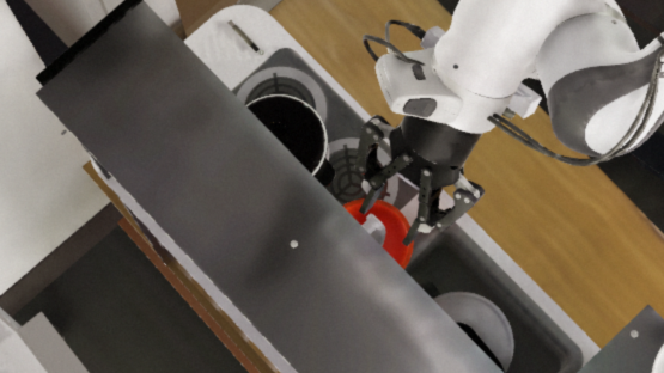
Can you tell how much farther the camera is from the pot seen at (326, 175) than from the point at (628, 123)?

0.49 m

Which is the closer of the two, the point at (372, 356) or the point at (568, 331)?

the point at (372, 356)

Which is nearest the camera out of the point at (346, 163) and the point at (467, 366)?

the point at (467, 366)

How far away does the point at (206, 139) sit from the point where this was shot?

1.59 m

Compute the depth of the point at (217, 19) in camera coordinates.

2.01 m

